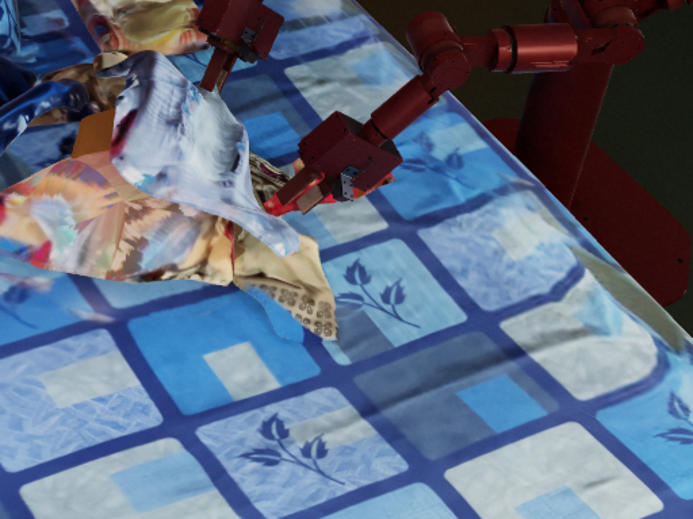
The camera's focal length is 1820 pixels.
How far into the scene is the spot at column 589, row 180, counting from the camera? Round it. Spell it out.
three hundred fifty-three centimetres
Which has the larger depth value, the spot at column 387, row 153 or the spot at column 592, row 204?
the spot at column 592, row 204
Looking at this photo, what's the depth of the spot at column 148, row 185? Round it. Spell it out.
two hundred forty-nine centimetres
